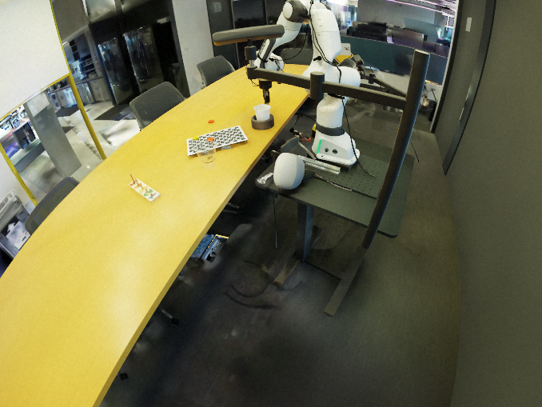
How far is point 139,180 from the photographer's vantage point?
1015 millimetres

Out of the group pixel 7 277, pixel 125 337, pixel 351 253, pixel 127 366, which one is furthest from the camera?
pixel 351 253

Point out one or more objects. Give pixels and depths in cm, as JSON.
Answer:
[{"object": "checkered board", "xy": [237, 137], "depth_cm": 119.3}, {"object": "white rounded gadget", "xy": [287, 177], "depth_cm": 90.8}, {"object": "clear cup", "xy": [207, 148], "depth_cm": 103.2}]

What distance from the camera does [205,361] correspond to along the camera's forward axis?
51.76 inches

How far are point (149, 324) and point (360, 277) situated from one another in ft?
5.279

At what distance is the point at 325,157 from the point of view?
1.040 meters

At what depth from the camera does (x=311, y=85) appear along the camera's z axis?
19.38 inches

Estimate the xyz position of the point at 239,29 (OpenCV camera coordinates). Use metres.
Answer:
(-0.074, -0.415, 0.484)

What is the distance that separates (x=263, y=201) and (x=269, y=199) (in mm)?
60

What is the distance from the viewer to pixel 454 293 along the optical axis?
1.484 metres

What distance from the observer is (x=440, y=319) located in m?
1.360

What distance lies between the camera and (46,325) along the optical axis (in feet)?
1.714

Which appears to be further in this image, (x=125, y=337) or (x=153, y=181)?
(x=153, y=181)

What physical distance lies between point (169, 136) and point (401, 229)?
1978 millimetres

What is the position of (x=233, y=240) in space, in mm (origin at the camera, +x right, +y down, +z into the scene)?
(-309, 305, 2010)

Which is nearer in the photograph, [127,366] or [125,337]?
[125,337]

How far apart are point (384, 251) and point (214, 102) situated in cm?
173.9

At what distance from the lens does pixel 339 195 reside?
94.8cm
